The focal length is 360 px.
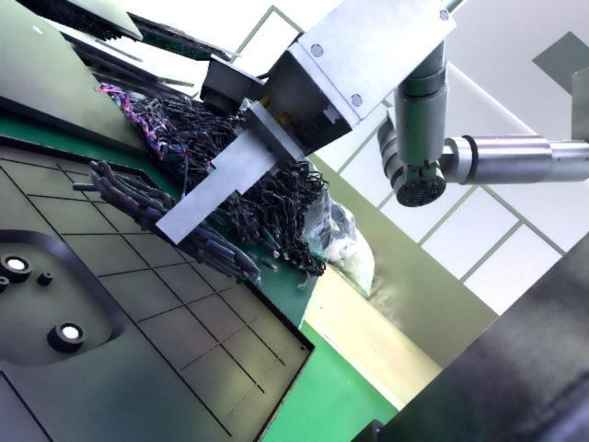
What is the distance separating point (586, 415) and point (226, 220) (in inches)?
14.34

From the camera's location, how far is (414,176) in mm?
514

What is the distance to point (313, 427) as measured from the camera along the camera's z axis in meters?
1.65

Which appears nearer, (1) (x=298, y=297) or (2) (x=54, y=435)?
(2) (x=54, y=435)

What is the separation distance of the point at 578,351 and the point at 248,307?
0.789 ft

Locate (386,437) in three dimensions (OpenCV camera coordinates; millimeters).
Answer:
(90, 214, 351)

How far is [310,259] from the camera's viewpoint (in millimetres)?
551

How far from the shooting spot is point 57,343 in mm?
153

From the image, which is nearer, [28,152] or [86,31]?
[28,152]

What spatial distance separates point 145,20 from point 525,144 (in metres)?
0.94

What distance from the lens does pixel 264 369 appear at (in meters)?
0.24

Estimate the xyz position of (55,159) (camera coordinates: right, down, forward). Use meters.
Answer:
(-0.183, -0.047, 0.273)

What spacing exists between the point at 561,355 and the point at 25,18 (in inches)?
25.17

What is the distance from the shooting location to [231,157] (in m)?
0.20

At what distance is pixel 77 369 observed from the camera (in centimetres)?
14.6

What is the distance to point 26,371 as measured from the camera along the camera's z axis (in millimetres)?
131

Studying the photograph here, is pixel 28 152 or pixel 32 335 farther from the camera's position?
pixel 28 152

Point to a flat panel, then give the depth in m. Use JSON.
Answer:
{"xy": [139, 68], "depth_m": 0.553}
